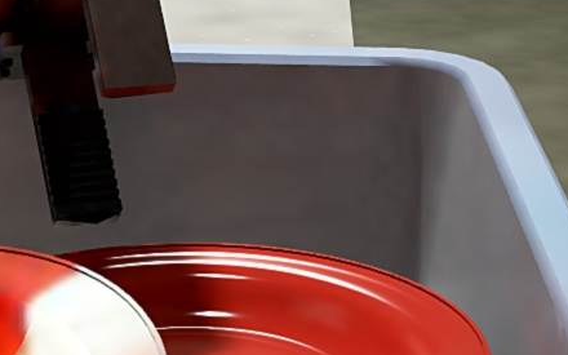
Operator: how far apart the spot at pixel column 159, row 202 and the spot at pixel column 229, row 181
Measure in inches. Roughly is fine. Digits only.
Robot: 1
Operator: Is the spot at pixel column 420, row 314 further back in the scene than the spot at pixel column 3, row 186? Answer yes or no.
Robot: No
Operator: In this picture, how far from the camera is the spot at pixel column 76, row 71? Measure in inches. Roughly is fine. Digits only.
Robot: 30
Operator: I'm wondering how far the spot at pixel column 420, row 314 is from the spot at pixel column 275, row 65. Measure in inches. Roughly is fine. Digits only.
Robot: 7
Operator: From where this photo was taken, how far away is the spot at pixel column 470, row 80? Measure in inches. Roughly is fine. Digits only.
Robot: 32
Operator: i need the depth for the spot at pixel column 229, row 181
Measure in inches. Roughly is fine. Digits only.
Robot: 33
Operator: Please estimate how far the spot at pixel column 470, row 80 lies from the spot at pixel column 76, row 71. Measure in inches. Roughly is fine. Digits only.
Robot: 6
